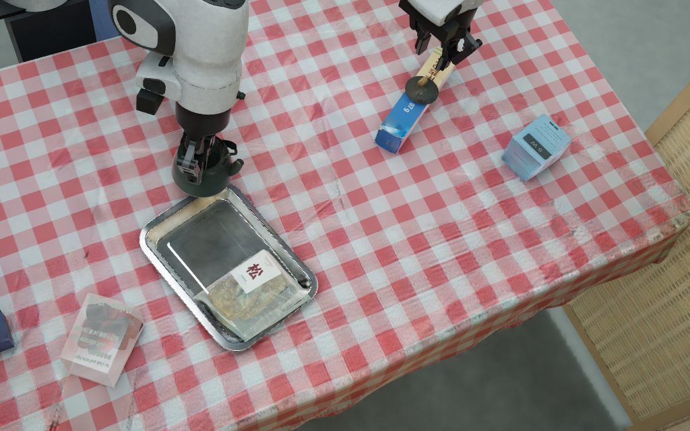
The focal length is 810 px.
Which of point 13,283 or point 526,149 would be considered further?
point 526,149

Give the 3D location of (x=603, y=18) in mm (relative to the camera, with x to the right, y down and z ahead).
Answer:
(827, -631, 2595)

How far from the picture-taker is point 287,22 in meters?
1.492

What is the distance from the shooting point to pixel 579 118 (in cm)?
149.3

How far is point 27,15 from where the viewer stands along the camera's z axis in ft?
4.650

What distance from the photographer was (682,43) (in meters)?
2.598

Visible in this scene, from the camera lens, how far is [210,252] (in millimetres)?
1268

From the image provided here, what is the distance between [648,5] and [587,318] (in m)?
1.223

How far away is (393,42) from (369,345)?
588 mm

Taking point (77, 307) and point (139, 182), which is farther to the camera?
point (139, 182)

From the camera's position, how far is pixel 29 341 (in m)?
1.168

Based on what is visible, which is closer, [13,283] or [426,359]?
[13,283]

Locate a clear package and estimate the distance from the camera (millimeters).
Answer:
(87, 349), 1097 millimeters

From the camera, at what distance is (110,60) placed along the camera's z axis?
1.399m

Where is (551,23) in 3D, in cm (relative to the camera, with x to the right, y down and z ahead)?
(40.4, -37.6, 158.6)

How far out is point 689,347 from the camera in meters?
1.667

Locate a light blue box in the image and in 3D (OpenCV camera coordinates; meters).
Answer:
(546, 137), at (0.343, -0.132, 1.378)

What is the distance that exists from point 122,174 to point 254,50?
1.096 ft

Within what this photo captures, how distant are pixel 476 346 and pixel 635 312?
41.3 cm
